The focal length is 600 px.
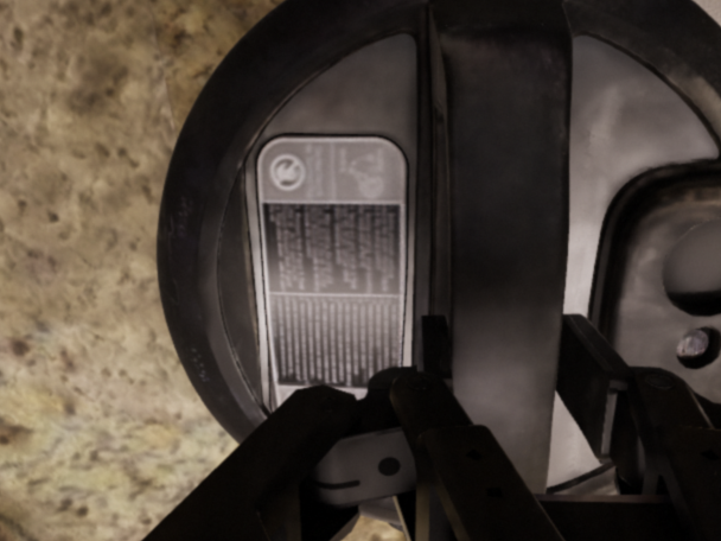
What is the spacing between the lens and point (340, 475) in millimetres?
119

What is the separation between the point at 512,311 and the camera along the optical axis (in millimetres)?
144

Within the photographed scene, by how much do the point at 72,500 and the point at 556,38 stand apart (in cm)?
34.9

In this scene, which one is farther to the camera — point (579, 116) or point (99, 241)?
point (99, 241)

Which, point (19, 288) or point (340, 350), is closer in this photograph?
point (340, 350)

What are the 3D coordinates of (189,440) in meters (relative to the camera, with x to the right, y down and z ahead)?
(-0.094, 0.093, 0.335)

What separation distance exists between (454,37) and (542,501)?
0.365 ft

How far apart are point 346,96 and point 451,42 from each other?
4.0 cm

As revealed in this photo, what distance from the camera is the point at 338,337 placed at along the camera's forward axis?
20.6 cm

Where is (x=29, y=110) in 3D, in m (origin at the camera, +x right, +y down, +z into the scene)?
(-0.150, -0.072, 0.276)

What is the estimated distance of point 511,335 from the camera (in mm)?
146

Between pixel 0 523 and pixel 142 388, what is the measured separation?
5.15 inches

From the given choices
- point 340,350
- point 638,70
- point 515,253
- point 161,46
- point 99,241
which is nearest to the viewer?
point 515,253

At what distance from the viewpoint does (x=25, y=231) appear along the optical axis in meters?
0.297

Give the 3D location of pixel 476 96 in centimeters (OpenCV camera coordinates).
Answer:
(2.8, -4.2, 14.6)

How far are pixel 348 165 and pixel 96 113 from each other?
152 millimetres

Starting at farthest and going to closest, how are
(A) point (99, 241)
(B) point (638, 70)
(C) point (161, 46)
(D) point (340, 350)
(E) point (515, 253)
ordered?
(A) point (99, 241) → (C) point (161, 46) → (D) point (340, 350) → (B) point (638, 70) → (E) point (515, 253)

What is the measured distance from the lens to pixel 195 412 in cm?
32.9

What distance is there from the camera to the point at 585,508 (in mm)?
94

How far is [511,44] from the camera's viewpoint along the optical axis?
0.488 ft

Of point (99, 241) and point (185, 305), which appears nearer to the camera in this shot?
point (185, 305)

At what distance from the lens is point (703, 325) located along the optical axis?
7.40 inches

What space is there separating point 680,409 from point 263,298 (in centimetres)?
13.1
